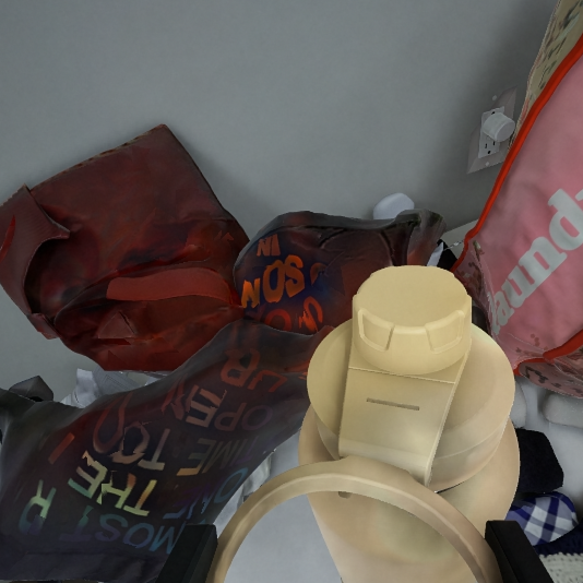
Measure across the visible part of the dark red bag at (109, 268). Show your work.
Real span ~ 21.7 cm
Endpoints: (31, 325), (214, 193)
Apparent span = sqrt((214 - 31)**2 + (325 - 193)**2) = 226 px
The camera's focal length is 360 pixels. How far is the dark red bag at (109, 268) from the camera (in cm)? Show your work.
Distance = focal length * real span / apparent span = 360 * 21.7 / 226 = 34.6 cm
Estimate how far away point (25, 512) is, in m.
0.256
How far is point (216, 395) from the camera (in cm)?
26.2
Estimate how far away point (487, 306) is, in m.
0.443
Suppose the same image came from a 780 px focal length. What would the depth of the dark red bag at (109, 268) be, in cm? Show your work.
Distance = focal length * real span / apparent span = 780 * 21.7 / 226 = 74.9 cm
